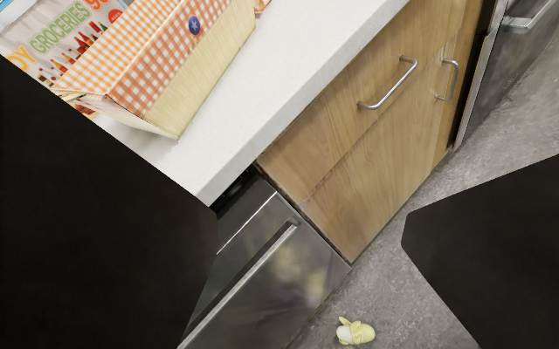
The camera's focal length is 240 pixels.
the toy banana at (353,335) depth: 81 centimetres
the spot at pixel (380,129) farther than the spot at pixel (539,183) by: 43 centimetres
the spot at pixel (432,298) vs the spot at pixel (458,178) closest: The spot at pixel (432,298)
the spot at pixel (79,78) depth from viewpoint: 33 centimetres
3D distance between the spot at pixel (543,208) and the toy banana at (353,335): 97 centimetres
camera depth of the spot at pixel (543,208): 3 centimetres
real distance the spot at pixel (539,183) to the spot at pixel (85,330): 6 centimetres
